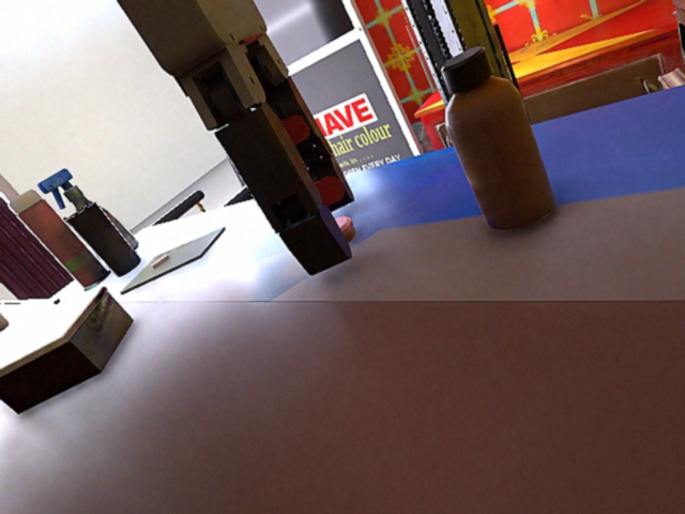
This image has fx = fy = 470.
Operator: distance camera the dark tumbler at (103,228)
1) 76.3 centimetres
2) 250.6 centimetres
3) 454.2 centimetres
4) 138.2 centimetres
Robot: 1
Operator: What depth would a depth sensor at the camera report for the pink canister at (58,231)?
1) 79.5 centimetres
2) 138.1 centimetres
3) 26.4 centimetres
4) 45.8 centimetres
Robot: 1
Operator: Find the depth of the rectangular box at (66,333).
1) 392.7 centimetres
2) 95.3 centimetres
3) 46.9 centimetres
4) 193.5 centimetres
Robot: 3
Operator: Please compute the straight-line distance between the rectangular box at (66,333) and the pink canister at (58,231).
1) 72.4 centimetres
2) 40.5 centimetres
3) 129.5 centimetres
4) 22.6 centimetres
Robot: 2
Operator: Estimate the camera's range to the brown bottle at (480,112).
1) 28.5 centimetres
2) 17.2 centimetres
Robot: 1
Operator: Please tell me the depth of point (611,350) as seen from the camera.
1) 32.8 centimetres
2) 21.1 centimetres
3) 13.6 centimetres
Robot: 2
